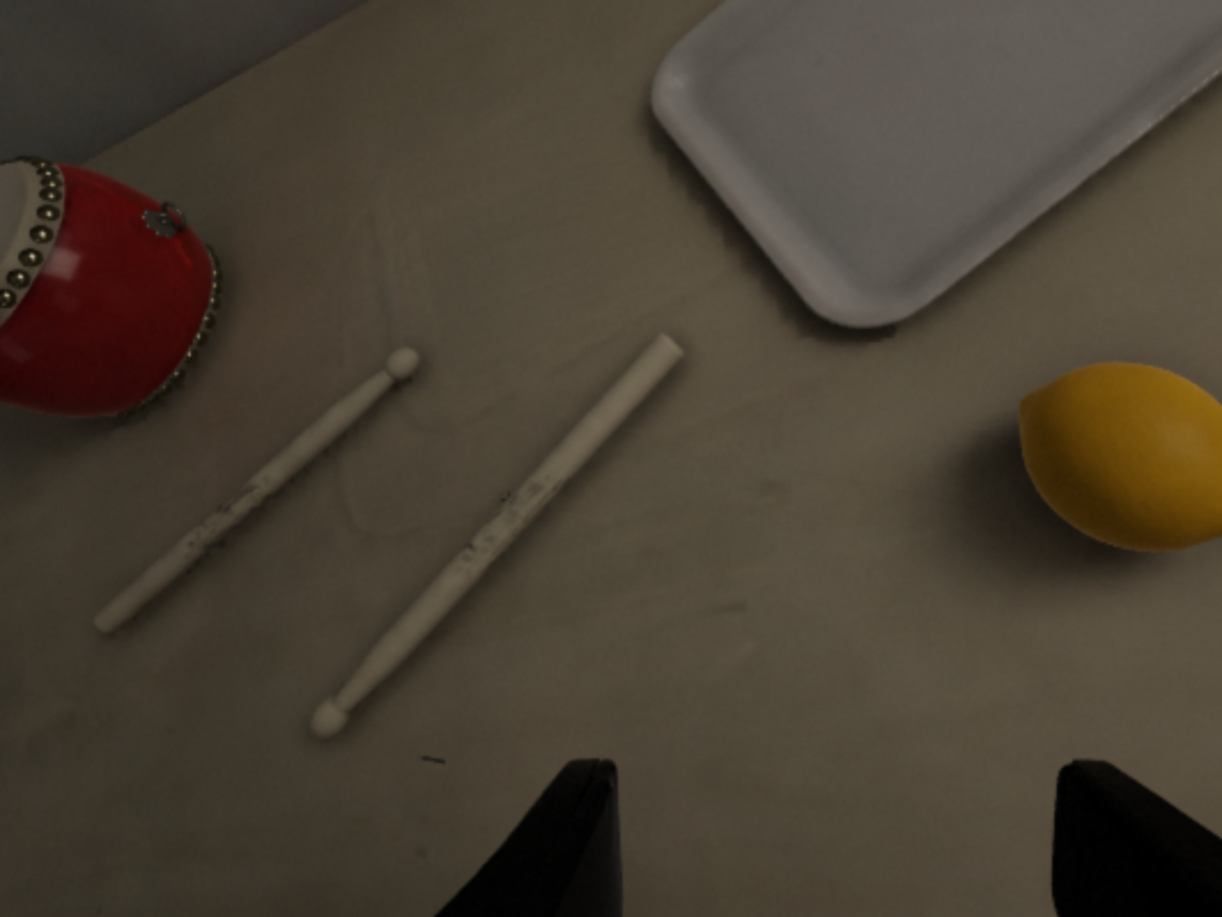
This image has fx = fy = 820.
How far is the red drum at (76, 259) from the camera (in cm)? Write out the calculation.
Real size: about 13.4 cm
Opposite edges: (16, 406), (111, 177)
Size in the image = sqrt((111 - 16)^2 + (406 - 177)^2) = 248 px
Distance = focal length * real size / size in the image = 820 * 13.4 / 248 = 44.3 cm
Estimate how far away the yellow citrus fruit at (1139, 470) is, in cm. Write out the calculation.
Real size: about 5.3 cm
Opposite edges: (1113, 363), (1160, 551)
Size in the image = sqrt((1160 - 1113)^2 + (551 - 363)^2) = 194 px
Distance = focal length * real size / size in the image = 820 * 5.3 / 194 = 22.4 cm
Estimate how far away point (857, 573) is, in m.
0.29
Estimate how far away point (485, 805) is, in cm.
31.4
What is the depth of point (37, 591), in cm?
48.1
